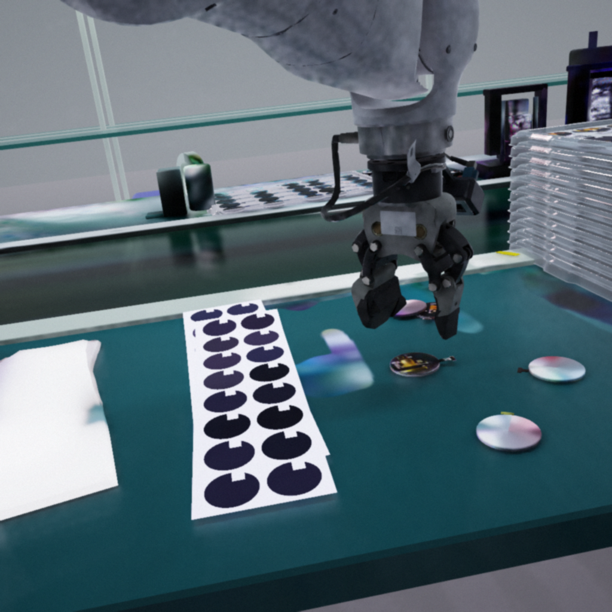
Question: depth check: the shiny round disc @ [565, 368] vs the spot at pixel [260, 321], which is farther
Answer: The spot at pixel [260, 321].

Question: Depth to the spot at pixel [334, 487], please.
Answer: 16.2 in.

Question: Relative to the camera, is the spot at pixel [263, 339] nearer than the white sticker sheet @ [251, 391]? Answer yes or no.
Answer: No.

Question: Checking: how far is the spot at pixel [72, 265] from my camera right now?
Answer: 41.5 in.

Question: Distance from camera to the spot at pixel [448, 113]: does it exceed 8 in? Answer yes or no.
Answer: Yes.

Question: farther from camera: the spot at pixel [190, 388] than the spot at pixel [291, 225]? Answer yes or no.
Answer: No.

